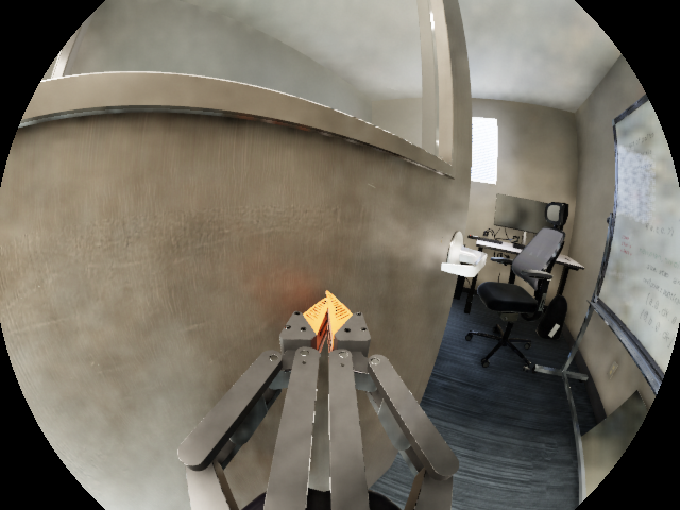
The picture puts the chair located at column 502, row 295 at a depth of fifty-six inches.
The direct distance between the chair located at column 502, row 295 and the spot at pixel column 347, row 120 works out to seventy inches.
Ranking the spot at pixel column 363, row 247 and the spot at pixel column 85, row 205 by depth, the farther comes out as the spot at pixel column 363, row 247.
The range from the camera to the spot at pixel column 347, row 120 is seven inches.
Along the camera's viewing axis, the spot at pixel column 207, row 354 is five inches out.
